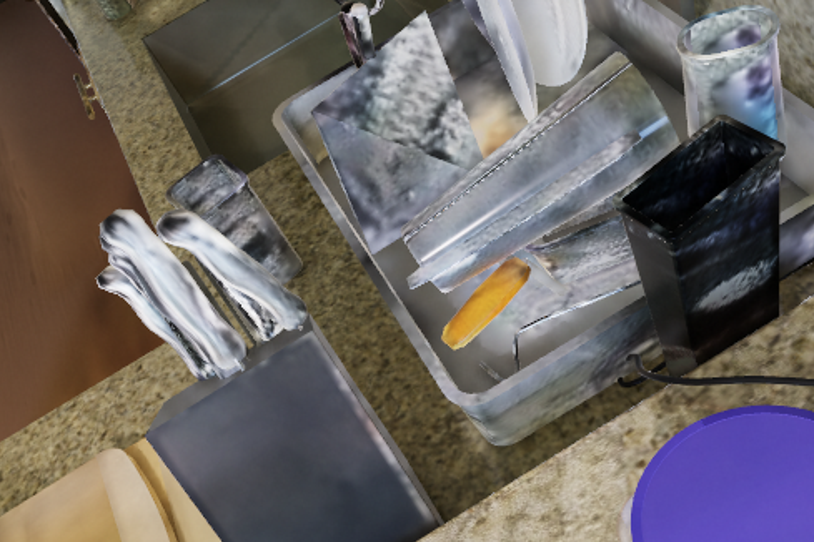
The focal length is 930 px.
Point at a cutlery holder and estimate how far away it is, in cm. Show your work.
Pixel: (728, 275)
Edge pixels: (636, 267), (780, 219)
Apparent size = sqrt((780 - 636)**2 + (267 - 219)**2) = 152 px
Actual size ~ 10.6 cm
Depth = focal length * actual size / apparent size = 930 * 10.6 / 152 = 64.9 cm
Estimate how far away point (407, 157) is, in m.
0.807
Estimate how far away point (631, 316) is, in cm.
74.9
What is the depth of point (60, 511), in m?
0.894
